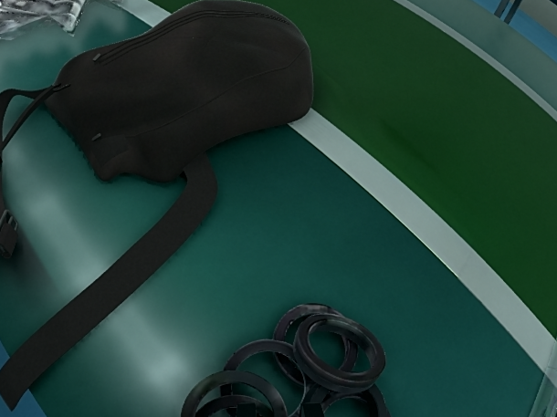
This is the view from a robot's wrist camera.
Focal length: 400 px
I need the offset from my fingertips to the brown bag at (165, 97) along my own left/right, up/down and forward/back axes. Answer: left: 78 mm; up: 154 mm; forward: 170 mm
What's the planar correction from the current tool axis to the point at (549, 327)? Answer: right: 263 mm; down: 26 mm
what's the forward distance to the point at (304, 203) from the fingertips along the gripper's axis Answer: roughly 169 mm
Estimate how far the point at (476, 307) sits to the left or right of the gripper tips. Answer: right: 174 mm
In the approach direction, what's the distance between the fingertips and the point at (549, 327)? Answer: roughly 116 mm
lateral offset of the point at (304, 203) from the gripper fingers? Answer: right: 31 mm
